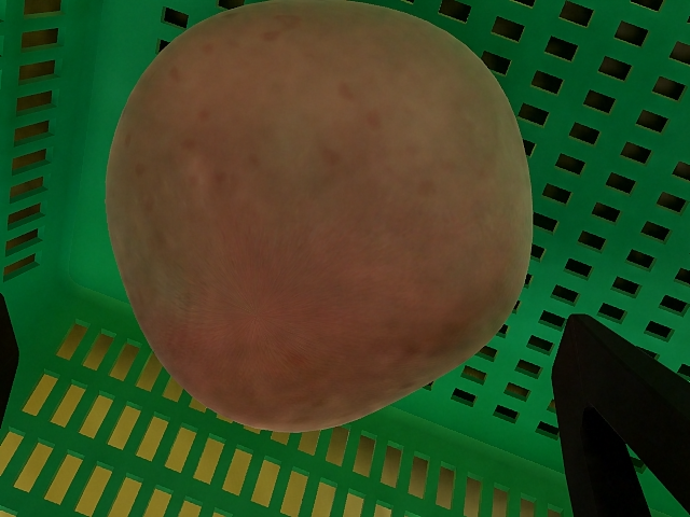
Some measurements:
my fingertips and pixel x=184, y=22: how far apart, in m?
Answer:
0.094 m
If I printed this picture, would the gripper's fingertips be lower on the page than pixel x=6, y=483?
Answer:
no
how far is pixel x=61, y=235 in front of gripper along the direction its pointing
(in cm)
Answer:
7.4 cm
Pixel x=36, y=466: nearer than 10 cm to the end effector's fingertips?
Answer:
no
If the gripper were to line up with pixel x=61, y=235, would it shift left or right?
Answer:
left
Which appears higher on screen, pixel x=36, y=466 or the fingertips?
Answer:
the fingertips
